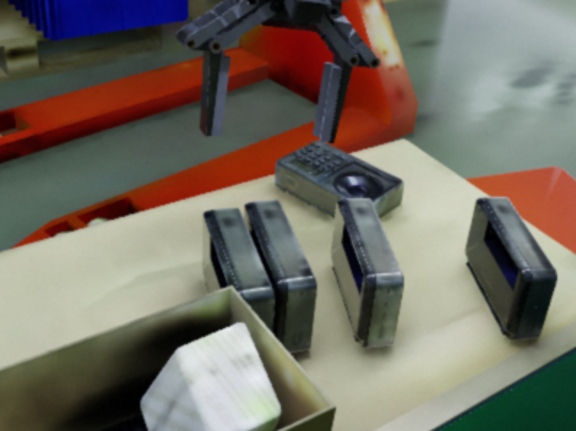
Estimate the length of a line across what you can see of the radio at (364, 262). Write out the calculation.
Real size: about 12.4 cm
Endpoints: (345, 198), (390, 345)
Apparent size = sqrt((390 - 345)^2 + (345 - 198)^2) = 154 px
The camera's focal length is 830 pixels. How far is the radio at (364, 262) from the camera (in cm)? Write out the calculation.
Distance from the camera = focal length * real size / apparent size = 830 * 12.4 / 154 = 66.8 cm
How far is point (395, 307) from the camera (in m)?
0.606
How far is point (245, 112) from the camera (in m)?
2.601
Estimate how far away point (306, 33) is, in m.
2.573
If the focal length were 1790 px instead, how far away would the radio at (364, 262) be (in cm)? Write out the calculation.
Distance from the camera = focal length * real size / apparent size = 1790 * 12.4 / 154 = 144.1 cm
